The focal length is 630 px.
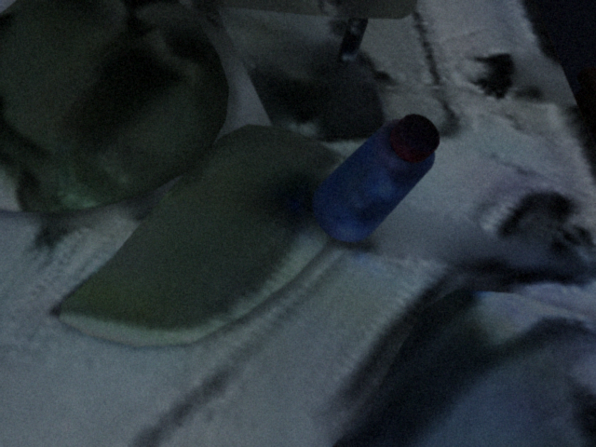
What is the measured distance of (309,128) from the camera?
482mm

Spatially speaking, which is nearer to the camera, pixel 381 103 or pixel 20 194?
pixel 20 194

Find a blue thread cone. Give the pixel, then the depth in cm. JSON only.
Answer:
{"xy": [370, 169], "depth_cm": 37.2}

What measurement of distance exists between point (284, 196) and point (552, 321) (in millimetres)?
204

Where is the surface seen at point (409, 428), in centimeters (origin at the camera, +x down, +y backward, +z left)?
(12.3, -37.9, -6.7)

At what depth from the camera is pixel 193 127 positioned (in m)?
0.430

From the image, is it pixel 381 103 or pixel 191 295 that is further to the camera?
pixel 381 103

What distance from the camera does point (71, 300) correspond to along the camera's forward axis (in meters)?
0.385

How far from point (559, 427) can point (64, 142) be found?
1.178 ft

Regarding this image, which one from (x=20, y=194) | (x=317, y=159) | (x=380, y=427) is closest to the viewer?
(x=380, y=427)

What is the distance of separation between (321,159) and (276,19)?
0.141 m

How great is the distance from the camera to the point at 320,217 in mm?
428

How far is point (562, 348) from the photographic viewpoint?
0.422m

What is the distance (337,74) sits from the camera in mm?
510

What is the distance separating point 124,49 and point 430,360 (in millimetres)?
297

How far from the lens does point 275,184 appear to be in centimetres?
44.4

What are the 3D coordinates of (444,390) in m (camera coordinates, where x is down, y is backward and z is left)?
(0.104, -0.393, -0.091)

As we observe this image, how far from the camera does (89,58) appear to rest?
0.438 metres
